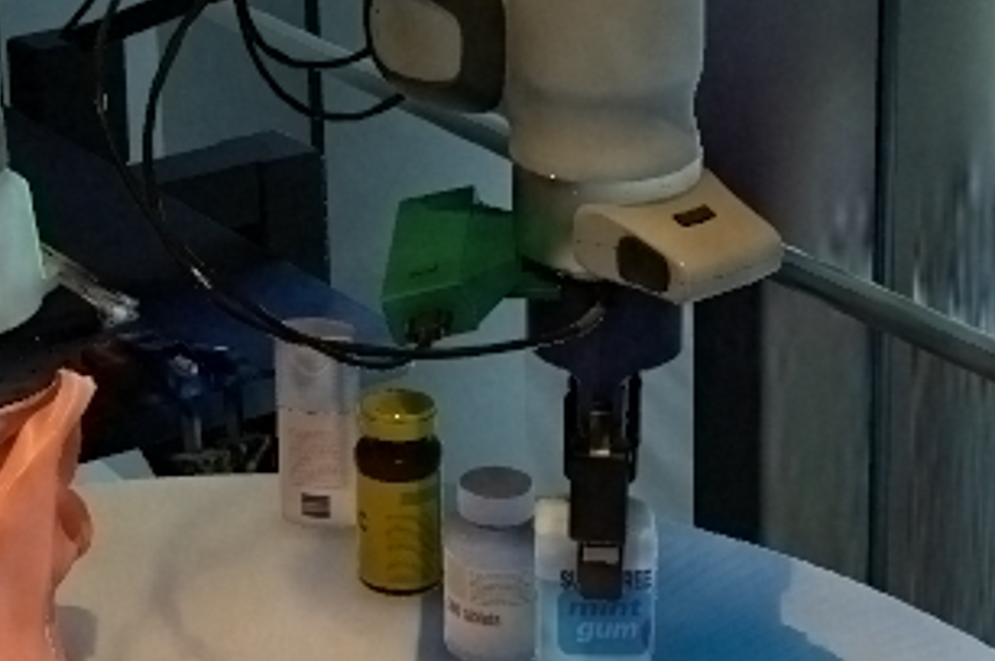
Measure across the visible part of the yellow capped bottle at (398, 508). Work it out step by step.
Real span ≈ 8.9 cm
Edges: (398, 440), (398, 595)
Span in pixels = 595 - 440 = 155 px
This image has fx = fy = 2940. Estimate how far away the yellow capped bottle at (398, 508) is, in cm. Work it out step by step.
Depth = focal length * real span / span in pixels = 2940 * 8.9 / 155 = 168.8 cm
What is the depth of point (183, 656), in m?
1.57
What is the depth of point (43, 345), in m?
2.01
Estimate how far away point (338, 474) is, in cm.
169.2
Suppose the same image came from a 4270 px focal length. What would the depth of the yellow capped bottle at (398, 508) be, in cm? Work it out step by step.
Depth = focal length * real span / span in pixels = 4270 * 8.9 / 155 = 245.2 cm
